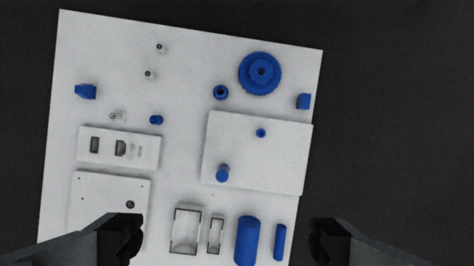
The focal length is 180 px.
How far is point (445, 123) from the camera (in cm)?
28.6
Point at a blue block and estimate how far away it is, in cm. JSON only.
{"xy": [81, 89], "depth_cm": 23.7}
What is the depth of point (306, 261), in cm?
29.2
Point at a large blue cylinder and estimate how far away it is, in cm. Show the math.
Pixel: (250, 247)
Opposite edges: (235, 239), (258, 242)
Size in the image = √((258 - 235)² + (242 - 239)²) = 23 px
True size ≈ 3.3 cm
Depth = focal length × true size / size in the image = 180 × 3.3 / 23 = 25.8 cm
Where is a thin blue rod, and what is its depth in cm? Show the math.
Pixel: (279, 231)
Opposite edges: (277, 261), (282, 224)
Size in the image = √((282 - 277)² + (261 - 224)²) = 37 px
True size ≈ 5.2 cm
Depth = focal length × true size / size in the image = 180 × 5.2 / 37 = 25.3 cm
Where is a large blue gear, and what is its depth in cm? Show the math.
Pixel: (249, 63)
Opposite edges: (238, 73), (281, 73)
Size in the image = 281 - 238 = 43 px
True size ≈ 6.2 cm
Depth = focal length × true size / size in the image = 180 × 6.2 / 43 = 26.0 cm
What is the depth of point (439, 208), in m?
0.292
